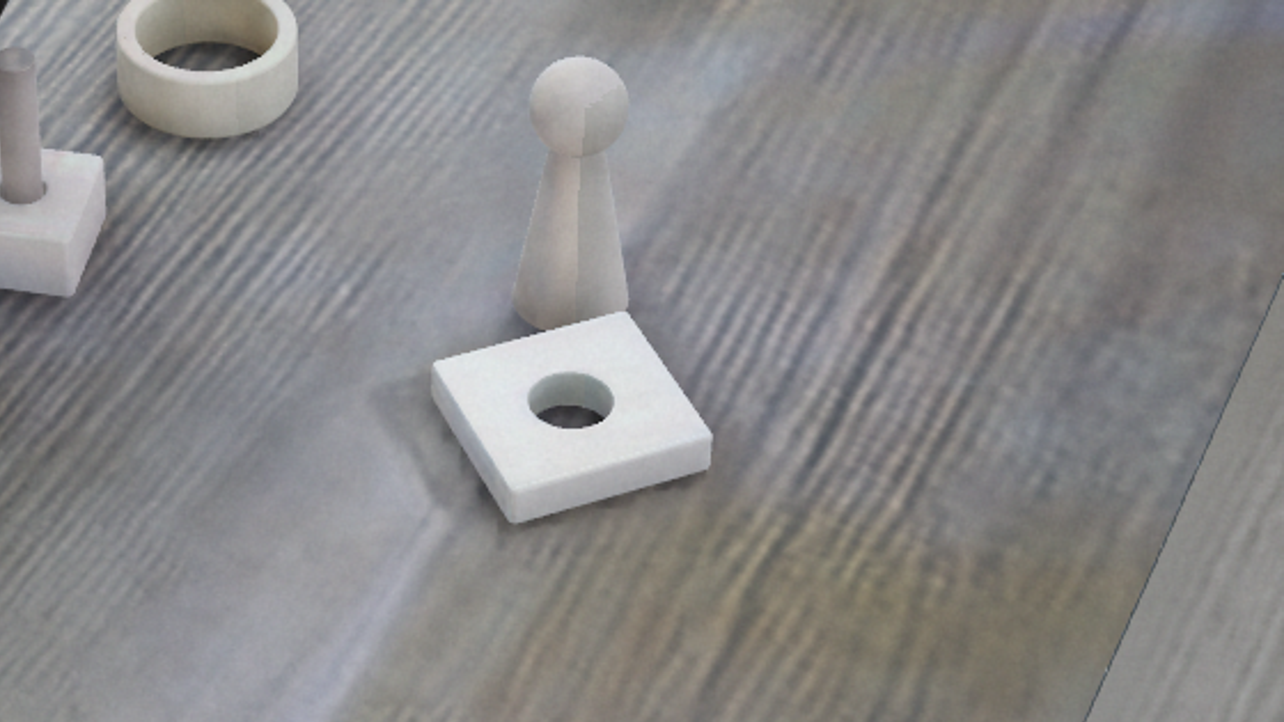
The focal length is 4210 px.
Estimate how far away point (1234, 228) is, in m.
0.910
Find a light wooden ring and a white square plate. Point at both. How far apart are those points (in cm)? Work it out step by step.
Light wooden ring: at (232, 115), depth ≈ 92.6 cm
White square plate: at (661, 438), depth ≈ 84.2 cm
Gap across the image ≈ 11.5 cm
Depth gap = 92.6 − 84.2 = 8.4 cm
Straight-line distance = √(gap across the image² + depth gap²) = √(11.5² + 8.4²) = 14.2 cm
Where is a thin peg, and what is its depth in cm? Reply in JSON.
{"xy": [21, 76], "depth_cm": 86.6}
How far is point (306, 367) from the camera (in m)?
0.872
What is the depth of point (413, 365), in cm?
87.3
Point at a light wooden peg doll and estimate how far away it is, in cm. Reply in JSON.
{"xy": [583, 209], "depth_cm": 86.4}
